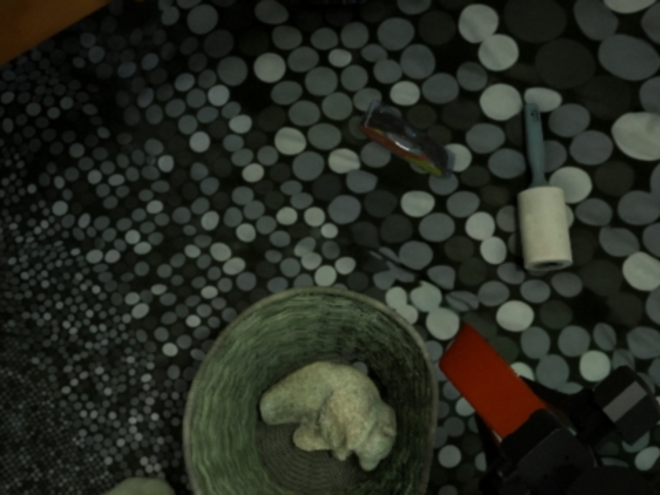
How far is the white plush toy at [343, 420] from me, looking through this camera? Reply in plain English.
Roughly 35.2in.
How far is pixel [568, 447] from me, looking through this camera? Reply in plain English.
Roughly 20.3in.
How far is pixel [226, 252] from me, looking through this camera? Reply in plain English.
Roughly 41.2in.
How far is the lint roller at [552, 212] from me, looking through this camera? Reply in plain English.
Roughly 38.2in.
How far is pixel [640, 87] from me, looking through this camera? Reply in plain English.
Roughly 40.8in.
